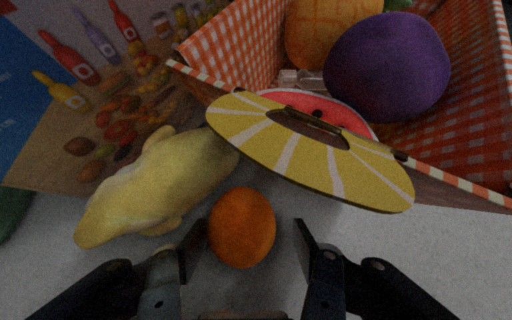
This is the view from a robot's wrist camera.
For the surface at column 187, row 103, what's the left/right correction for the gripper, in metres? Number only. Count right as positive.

-0.064

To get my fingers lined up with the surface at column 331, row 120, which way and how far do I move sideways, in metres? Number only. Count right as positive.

0.065

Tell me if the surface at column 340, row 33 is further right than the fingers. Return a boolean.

True

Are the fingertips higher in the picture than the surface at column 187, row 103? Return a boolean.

False

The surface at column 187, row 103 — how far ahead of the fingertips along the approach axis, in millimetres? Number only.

37

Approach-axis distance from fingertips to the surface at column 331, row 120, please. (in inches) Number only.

0.2

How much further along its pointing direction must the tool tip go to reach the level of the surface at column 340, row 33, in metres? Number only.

0.041

